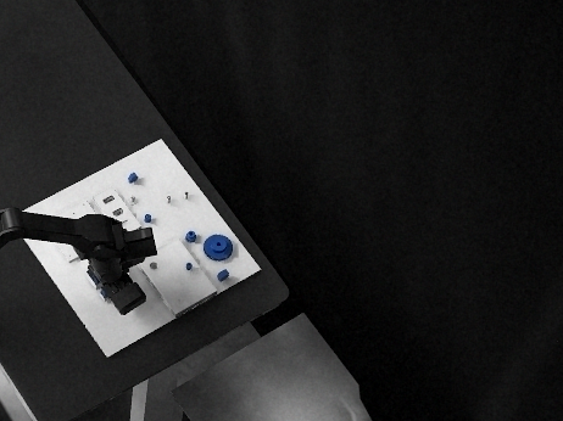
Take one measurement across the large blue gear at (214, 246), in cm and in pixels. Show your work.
Actual size ≈ 6.3 cm
Edges: (203, 245), (232, 250)
Size in the image = √((232 − 203)² + (250 − 245)²) = 29 px
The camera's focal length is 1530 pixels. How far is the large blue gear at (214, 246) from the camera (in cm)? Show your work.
Distance = focal length × actual size / size in the image = 1530 × 6.3 / 29 = 332.4 cm
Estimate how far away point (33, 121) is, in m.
3.344
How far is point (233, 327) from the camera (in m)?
3.163
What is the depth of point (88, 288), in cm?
315.9
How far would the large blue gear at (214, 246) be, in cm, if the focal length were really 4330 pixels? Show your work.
Distance = focal length × actual size / size in the image = 4330 × 6.3 / 29 = 940.7 cm
